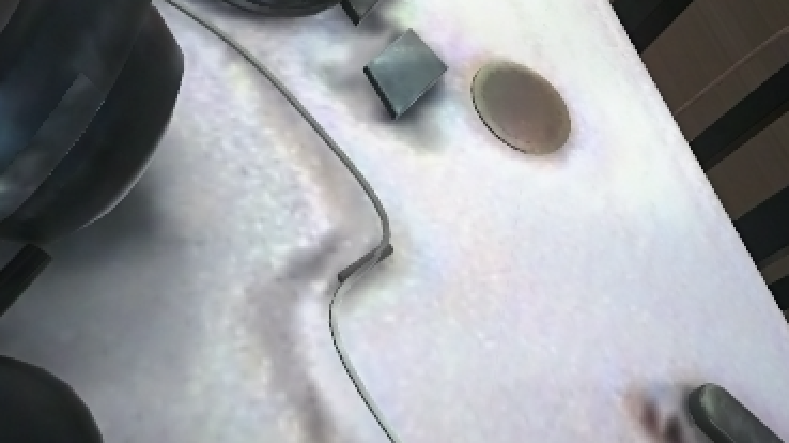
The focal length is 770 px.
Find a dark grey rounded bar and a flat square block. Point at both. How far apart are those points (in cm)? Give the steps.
Dark grey rounded bar: at (717, 409), depth ≈ 34.0 cm
Flat square block: at (405, 60), depth ≈ 37.6 cm
Difference across the image ≈ 21.2 cm
Depth difference = 37.6 - 34.0 = 3.6 cm
Total distance = √(difference across the image² + depth difference²) = √(21.2² + 3.6²) = 21.5 cm
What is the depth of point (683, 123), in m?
1.655
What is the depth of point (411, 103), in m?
0.367
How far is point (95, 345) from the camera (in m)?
0.257
